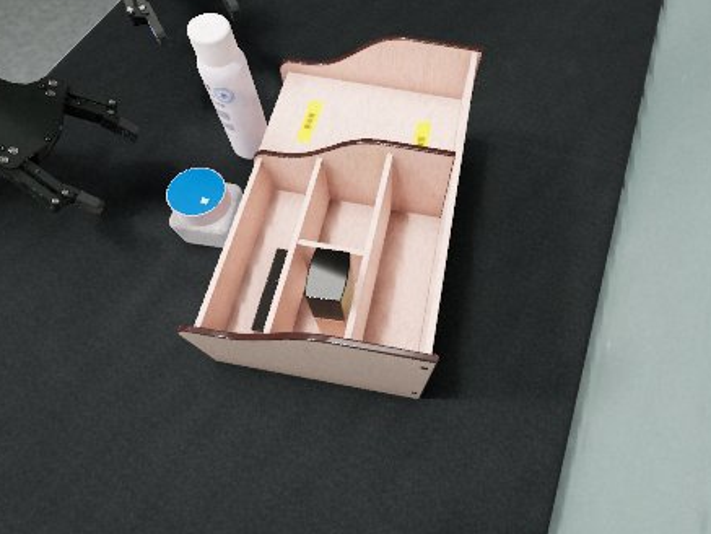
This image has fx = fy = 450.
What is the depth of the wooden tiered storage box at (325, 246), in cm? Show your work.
Real size ≈ 30.0 cm
Endpoints: (301, 377), (365, 44)
Size in the image = √((365 - 301)² + (377 - 44)²) = 339 px
Distance = focal length · real size / size in the image = 450 · 30.0 / 339 = 39.8 cm
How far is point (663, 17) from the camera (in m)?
0.64
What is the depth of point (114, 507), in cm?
36.7
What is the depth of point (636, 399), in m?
0.33
